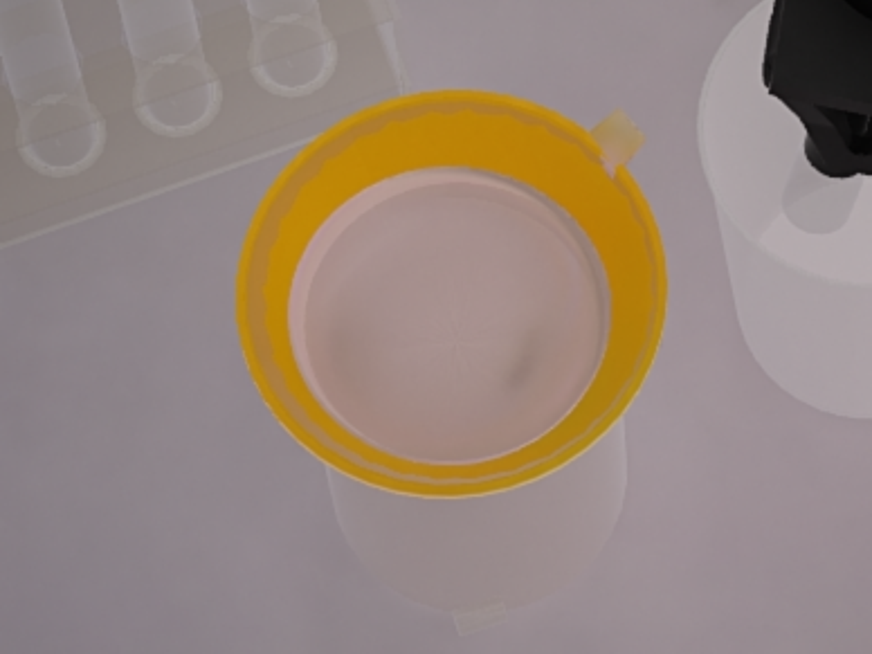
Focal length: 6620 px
Can I get the width of the yellow funnel? Answer in metres. -> 0.11 m.
please estimate depth for the yellow funnel
Answer in metres. -> 1.76 m.
